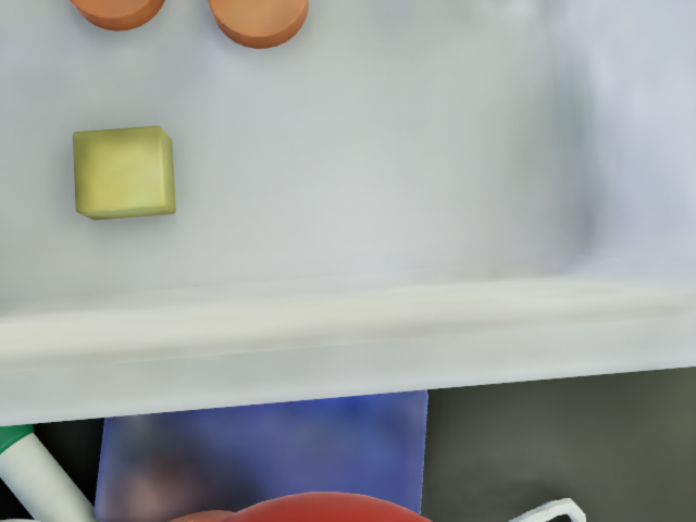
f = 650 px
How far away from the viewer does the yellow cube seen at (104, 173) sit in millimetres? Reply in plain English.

Roughly 218 mm.

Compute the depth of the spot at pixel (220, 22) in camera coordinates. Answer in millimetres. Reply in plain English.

Roughly 231 mm.

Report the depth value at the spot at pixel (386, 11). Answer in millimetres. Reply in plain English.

About 244 mm.

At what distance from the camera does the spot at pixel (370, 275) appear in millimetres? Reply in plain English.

I'd say 228 mm.

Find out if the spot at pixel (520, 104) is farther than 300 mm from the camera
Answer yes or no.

no

